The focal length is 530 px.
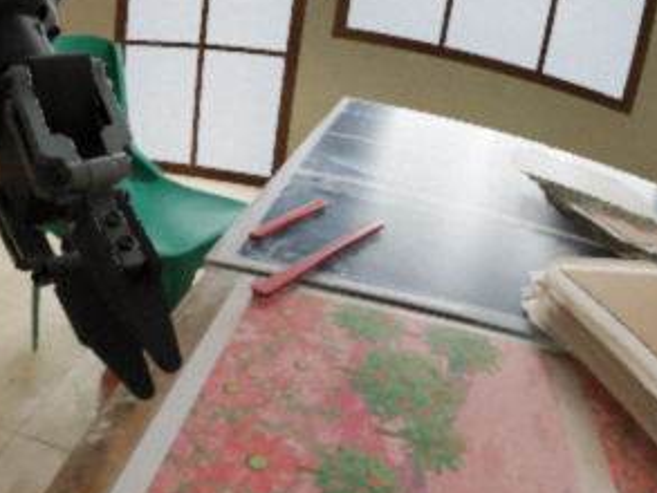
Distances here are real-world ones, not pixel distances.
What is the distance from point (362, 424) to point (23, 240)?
183 mm

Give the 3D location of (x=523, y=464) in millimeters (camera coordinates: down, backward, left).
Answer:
(110, -248, -104)

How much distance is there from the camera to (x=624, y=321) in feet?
1.073

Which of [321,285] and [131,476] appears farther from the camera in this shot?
[321,285]

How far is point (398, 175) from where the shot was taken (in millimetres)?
701

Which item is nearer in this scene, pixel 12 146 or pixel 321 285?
pixel 12 146

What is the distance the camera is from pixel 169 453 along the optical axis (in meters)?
0.217

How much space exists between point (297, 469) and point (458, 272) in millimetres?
273

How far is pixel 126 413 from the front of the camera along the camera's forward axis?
0.772 feet

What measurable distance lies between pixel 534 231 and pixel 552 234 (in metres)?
0.029

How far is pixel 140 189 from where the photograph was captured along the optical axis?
1.300 metres

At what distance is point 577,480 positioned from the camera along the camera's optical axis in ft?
0.792

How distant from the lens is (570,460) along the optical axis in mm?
255

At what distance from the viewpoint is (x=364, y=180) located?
65.3cm

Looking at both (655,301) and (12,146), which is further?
(655,301)

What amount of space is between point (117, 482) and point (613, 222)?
60.0 cm

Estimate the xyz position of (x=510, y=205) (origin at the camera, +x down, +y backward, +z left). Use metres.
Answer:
(-0.061, -0.684, -0.242)
